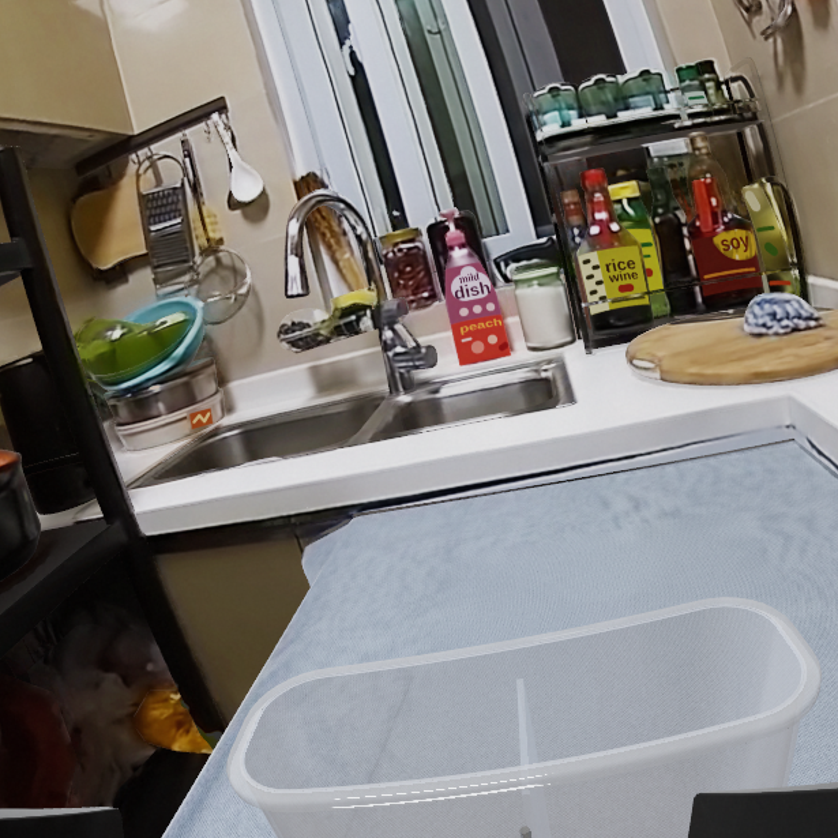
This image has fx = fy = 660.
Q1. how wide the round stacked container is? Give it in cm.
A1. about 12.7 cm

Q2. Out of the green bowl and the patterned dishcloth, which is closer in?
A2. the patterned dishcloth

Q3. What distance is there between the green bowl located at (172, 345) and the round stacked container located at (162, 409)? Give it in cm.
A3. about 13.1 cm

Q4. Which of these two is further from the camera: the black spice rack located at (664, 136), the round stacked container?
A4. the round stacked container

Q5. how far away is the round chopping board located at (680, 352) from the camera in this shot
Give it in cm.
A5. about 78.5 cm

